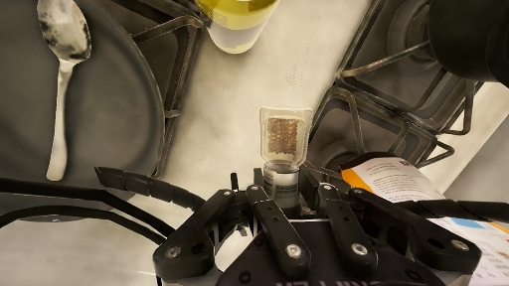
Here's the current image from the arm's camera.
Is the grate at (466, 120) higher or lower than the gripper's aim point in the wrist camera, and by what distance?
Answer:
up 45 mm
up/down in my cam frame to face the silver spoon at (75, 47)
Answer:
up
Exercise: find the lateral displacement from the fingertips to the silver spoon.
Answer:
left 180 mm
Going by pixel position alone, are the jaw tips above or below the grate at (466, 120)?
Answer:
below
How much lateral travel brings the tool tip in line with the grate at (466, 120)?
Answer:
right 268 mm
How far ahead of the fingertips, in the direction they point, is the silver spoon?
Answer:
21 mm
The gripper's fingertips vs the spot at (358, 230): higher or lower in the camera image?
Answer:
higher
